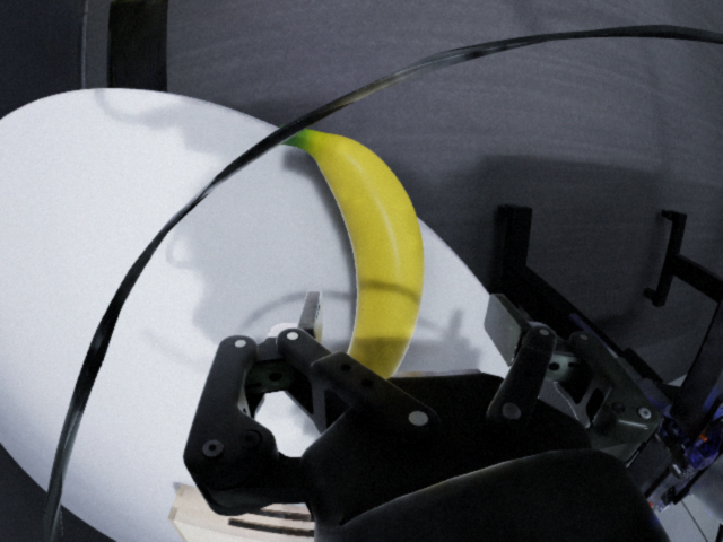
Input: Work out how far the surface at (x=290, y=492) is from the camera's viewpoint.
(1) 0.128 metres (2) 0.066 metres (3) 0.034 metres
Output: (2) 0.066 metres
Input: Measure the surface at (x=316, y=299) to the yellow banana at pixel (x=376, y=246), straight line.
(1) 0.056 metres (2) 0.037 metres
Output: (2) 0.037 metres
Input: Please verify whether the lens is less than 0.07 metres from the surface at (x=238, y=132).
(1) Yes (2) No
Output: (2) No
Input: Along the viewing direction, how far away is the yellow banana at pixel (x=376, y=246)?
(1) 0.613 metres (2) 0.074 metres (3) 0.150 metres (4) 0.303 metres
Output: (3) 0.150 metres
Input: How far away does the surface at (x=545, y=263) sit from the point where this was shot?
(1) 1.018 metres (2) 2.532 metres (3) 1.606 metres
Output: (1) 1.018 metres
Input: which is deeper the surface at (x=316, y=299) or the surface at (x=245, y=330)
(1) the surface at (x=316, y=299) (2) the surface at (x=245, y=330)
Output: (2) the surface at (x=245, y=330)
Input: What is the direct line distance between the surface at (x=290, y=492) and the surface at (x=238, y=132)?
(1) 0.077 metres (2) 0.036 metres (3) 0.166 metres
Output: (3) 0.166 metres
